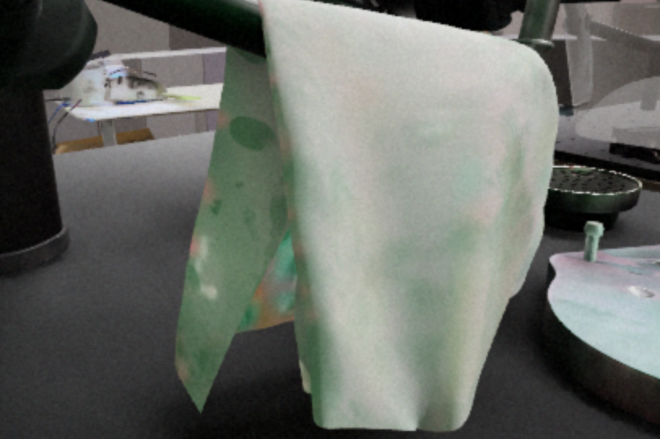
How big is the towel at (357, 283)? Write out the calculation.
Physical size ≈ 15.0 cm
Endpoints: (331, 429), (406, 18)
Apparent size = √((406 − 331)² + (429 − 18)²) = 418 px
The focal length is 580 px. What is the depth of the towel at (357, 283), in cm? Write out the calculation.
Depth = focal length × physical size ÷ apparent size = 580 × 15.0 ÷ 418 = 20.8 cm
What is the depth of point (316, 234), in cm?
20.1
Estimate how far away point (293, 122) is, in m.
0.199
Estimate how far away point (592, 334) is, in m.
0.288
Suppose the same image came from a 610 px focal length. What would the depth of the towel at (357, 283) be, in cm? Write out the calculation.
Depth = focal length × physical size ÷ apparent size = 610 × 15.0 ÷ 418 = 21.9 cm
